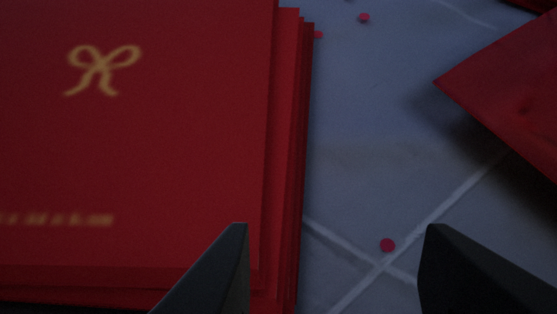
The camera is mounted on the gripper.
Is the arm lined up on the flat red packaging located at x=306, y=114, give or take 2cm? True or false? false
Figure out the distance from the fingertips to the point at x=369, y=19. ~19.4cm
does the gripper need to shift left to line up with the point at x=90, y=64
True or false? true
How much reach is still needed along the approach axis to get level with the flat red packaging located at x=306, y=114? ~12.2cm
Q: lateral offset of the point at x=292, y=221 from the end effector's fingertips. 0.5cm left
In the direction the gripper is pointing, how far off is the point at x=292, y=221? ~6.8cm
